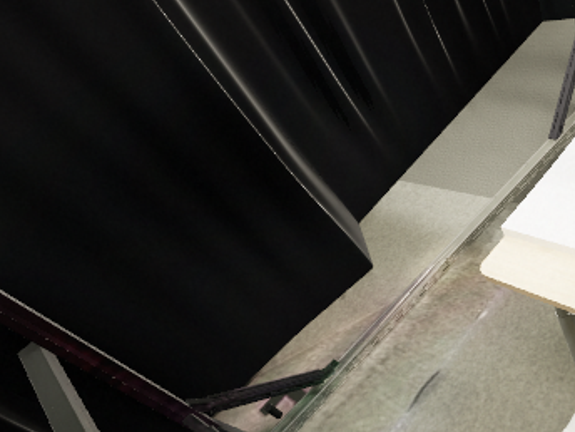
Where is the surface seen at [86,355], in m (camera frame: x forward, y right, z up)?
(1.399, -0.413, -0.341)

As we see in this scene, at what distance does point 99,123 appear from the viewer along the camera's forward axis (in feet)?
5.884

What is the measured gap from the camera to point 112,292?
1942 millimetres

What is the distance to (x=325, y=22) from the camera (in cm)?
232.3

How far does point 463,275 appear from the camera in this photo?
187.1 cm

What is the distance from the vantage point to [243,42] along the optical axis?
2.146 meters

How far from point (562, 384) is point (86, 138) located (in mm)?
1561

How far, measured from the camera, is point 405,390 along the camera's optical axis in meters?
1.650

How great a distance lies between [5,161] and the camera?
5.698 ft

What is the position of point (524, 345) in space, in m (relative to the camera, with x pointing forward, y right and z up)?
(1.474, 0.776, -0.423)

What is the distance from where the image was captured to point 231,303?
2.078 m

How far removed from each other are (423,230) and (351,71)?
78.8cm

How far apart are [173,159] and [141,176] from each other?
104mm

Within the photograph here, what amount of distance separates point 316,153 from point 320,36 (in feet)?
1.603

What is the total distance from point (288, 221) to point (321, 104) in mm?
633

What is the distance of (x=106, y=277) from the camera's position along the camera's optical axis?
6.313ft

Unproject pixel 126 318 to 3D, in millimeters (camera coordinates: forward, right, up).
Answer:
(1964, -463, -363)

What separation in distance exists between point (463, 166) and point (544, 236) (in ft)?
5.502
